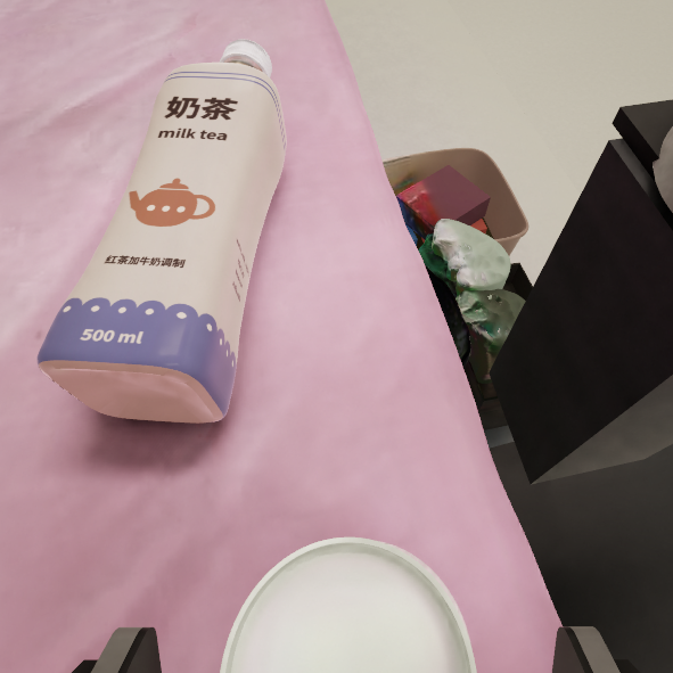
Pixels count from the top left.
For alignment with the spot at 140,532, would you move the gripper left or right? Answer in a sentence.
Compared with the jaws, the spot at 140,532 is off to the left.
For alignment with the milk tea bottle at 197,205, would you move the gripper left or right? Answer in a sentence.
Compared with the jaws, the milk tea bottle at 197,205 is off to the left.
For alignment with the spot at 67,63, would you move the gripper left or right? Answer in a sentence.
Compared with the jaws, the spot at 67,63 is off to the left.
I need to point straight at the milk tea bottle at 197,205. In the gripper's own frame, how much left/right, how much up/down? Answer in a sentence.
To line the gripper up with the milk tea bottle at 197,205 in its own frame, it should move 7 centimetres to the left and 9 centimetres up.
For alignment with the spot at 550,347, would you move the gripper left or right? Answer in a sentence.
Compared with the jaws, the spot at 550,347 is off to the right.
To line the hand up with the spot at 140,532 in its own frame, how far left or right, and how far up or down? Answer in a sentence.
The sideways and vertical offset from the gripper's axis to the spot at 140,532 is 9 centimetres to the left and 3 centimetres down.
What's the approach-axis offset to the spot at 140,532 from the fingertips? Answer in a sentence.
The gripper's remaining advance to be level with the spot at 140,532 is 7 centimetres.
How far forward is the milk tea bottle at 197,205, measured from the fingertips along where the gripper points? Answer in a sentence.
Along the gripper's pointing direction, the milk tea bottle at 197,205 lies ahead of the fingertips by 12 centimetres.
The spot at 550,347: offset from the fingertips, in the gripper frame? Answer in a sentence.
In the tool frame, the offset from the fingertips to the spot at 550,347 is 17 centimetres to the right, 5 centimetres down and 33 centimetres forward.
